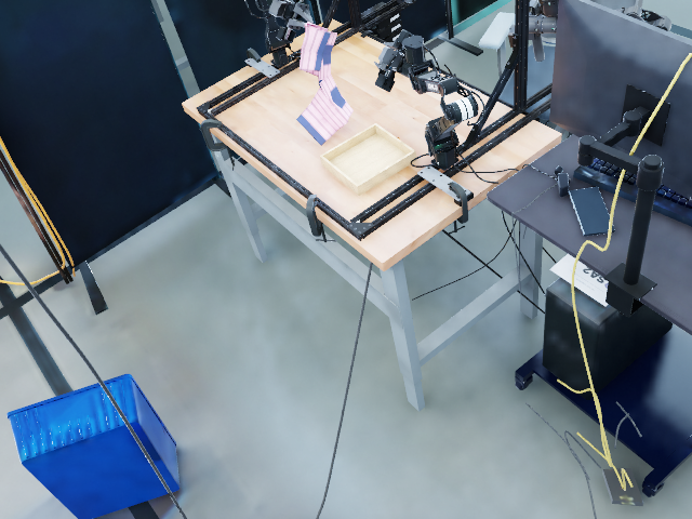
Q: Depth to the surface at <356, 110>, please. I need it in m.
A: about 2.58 m
Q: What is the distance between the camera and the box at <367, 148> in m?
A: about 2.42 m
Q: Could you estimate how far the trousers at <335, 109> is from the camera in m?
A: about 2.42 m
Q: Guess how far the surface at <92, 7> is from the lens. I need it in m.
A: about 2.94 m
Q: How far off is the surface at <439, 429> from whoever took this picture in m?
A: about 2.71 m
Q: Is the surface at <507, 464> located more distant from the camera compared to the surface at <484, 323>?
A: no
Q: Work out how far the surface at <521, 488> is from the camera's viewpoint. I need it in m.
A: about 2.51 m
Q: Compute the depth of the surface at <533, 243> in camera coordinates. I need it in m.
A: about 2.64 m
